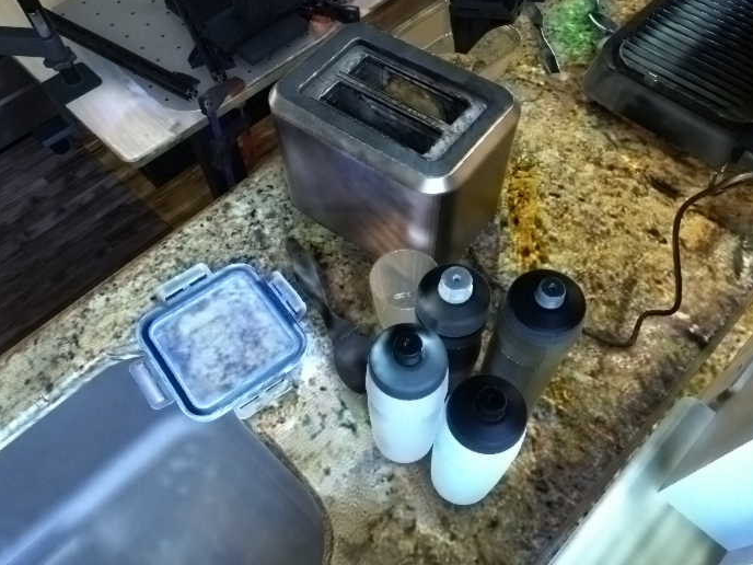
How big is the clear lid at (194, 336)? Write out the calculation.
Physical size ≈ 22.2 cm
Endpoints: (136, 325), (304, 359)
Apparent size = sqrt((304 - 136)^2 + (359 - 325)^2) = 171 px
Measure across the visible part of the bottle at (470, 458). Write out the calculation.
Physical size ≈ 7.0 cm
Endpoints: (433, 441), (503, 474)
Apparent size = sqrt((503 - 433)^2 + (474 - 441)^2) = 77 px
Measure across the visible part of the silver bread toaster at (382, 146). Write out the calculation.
Physical size ≈ 30.4 cm
Endpoints: (269, 94), (500, 200)
Apparent size = sqrt((500 - 269)^2 + (200 - 94)^2) = 254 px
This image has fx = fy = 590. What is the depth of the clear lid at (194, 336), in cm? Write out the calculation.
Depth = focal length * physical size / apparent size = 590 * 22.2 / 171 = 76.6 cm
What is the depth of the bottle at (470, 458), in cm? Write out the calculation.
Depth = focal length * physical size / apparent size = 590 * 7.0 / 77 = 53.6 cm
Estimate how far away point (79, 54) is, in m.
1.13
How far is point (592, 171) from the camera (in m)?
0.86
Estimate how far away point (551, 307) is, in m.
0.48
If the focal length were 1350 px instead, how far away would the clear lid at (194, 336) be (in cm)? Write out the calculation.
Depth = focal length * physical size / apparent size = 1350 * 22.2 / 171 = 175.3 cm
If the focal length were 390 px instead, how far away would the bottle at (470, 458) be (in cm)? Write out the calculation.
Depth = focal length * physical size / apparent size = 390 * 7.0 / 77 = 35.5 cm
